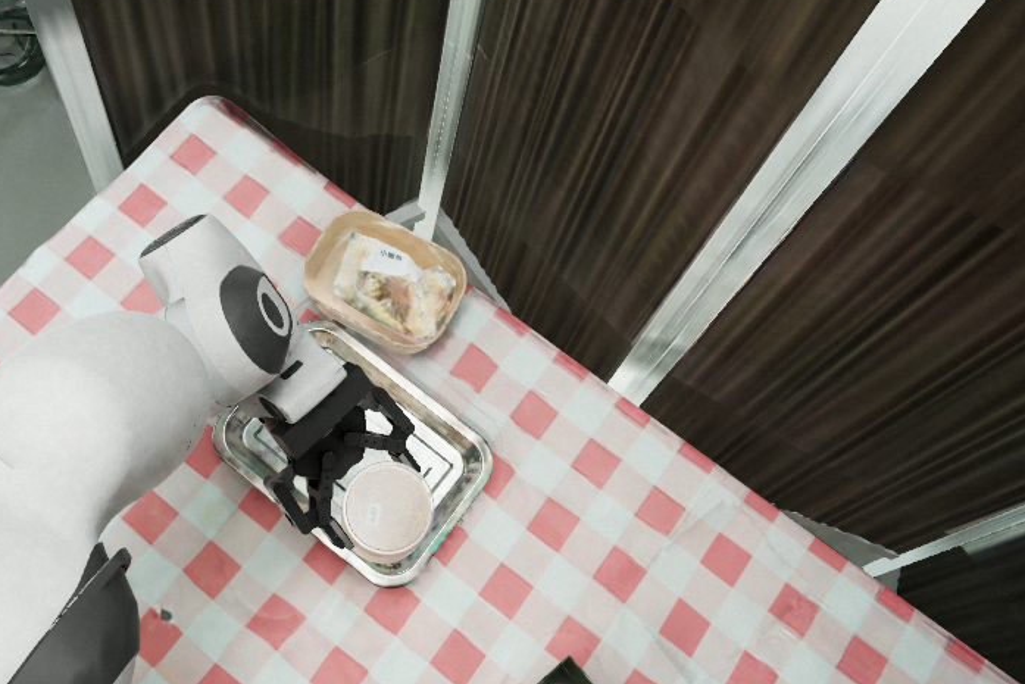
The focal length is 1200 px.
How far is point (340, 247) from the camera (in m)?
1.33
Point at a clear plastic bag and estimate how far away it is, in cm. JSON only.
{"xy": [383, 287], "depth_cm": 125.3}
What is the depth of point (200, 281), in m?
0.95
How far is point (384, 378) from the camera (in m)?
1.26
